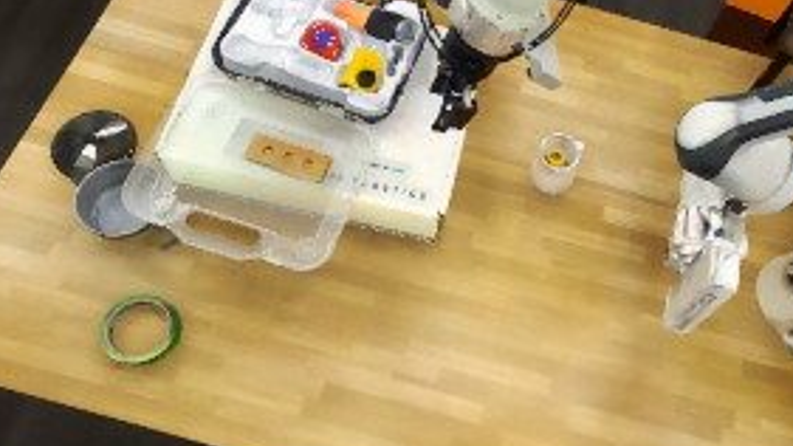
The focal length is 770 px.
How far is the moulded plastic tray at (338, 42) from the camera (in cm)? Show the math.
Real span ≈ 27.2 cm
Endpoints: (244, 11), (411, 67)
Apparent span = √((411 - 244)² + (67 - 11)²) = 176 px
Depth = focal length × real span / apparent span = 770 × 27.2 / 176 = 119.0 cm
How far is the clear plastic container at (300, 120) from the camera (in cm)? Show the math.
Real span ≈ 28.3 cm
Endpoints: (197, 75), (375, 154)
Apparent span = √((375 - 197)² + (154 - 75)²) = 195 px
Depth = focal length × real span / apparent span = 770 × 28.3 / 195 = 111.7 cm
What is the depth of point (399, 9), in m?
1.208
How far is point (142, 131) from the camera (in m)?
1.233
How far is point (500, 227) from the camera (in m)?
1.245
